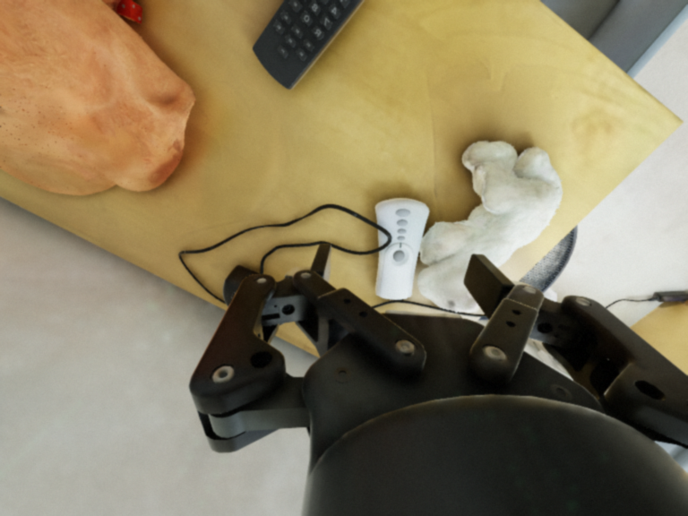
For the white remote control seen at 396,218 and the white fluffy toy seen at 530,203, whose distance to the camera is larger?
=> the white remote control
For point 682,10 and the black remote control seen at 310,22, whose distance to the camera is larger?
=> point 682,10
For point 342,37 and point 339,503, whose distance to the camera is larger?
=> point 342,37
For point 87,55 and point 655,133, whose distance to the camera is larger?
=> point 655,133
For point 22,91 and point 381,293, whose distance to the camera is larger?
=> point 381,293
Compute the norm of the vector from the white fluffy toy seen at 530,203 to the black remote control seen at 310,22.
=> 25.4 centimeters
